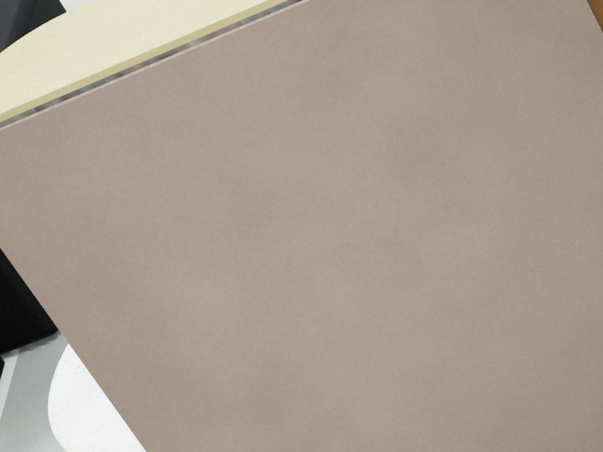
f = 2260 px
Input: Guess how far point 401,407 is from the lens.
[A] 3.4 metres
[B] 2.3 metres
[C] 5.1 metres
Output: B
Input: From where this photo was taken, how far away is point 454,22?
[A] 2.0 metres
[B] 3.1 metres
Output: A
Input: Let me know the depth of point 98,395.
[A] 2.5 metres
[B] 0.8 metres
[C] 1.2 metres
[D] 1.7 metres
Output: A
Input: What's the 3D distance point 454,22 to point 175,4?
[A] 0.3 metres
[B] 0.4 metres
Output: A
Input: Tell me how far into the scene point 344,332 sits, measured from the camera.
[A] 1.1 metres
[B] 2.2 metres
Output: B
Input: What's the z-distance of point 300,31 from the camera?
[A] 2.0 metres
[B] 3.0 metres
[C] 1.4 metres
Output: A
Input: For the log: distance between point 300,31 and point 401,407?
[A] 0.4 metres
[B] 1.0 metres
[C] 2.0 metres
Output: A
